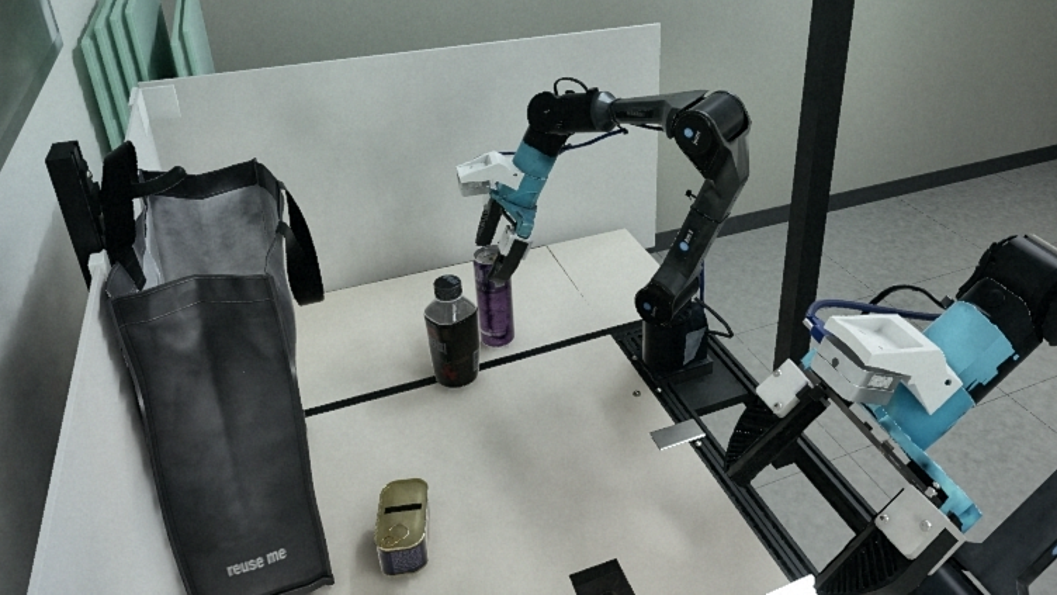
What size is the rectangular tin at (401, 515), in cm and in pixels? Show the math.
Physical size ≈ 10.8 cm
Edges: (401, 479), (401, 574)
Size in pixels = 574 - 479 = 95 px
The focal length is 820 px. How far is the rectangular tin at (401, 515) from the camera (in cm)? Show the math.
Depth = focal length * physical size / size in pixels = 820 * 10.8 / 95 = 93.2 cm
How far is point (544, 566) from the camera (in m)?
0.939
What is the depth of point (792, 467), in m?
2.232
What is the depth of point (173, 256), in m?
0.981
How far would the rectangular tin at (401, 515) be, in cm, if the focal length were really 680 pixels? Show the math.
Depth = focal length * physical size / size in pixels = 680 * 10.8 / 95 = 77.3 cm
